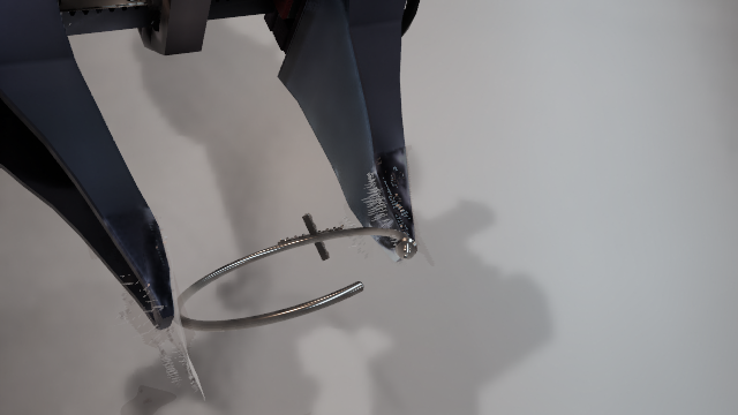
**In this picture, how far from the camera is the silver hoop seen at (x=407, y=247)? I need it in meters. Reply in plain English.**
The z-distance from the camera to the silver hoop seen at (x=407, y=247) is 0.131 m.

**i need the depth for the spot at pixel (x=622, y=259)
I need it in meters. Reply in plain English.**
From the lens, the spot at pixel (x=622, y=259) is about 0.283 m away.

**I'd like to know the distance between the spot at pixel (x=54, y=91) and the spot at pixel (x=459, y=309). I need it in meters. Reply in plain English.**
In the real scene, the spot at pixel (x=54, y=91) and the spot at pixel (x=459, y=309) are separated by 0.188 m, point to point.

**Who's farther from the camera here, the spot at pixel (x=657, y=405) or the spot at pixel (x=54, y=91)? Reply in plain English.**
Checking the spot at pixel (x=657, y=405) against the spot at pixel (x=54, y=91), the farther from the camera turns out to be the spot at pixel (x=657, y=405).

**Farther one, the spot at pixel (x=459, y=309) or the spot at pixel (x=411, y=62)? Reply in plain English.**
For the spot at pixel (x=459, y=309) versus the spot at pixel (x=411, y=62), the deeper object is the spot at pixel (x=411, y=62).

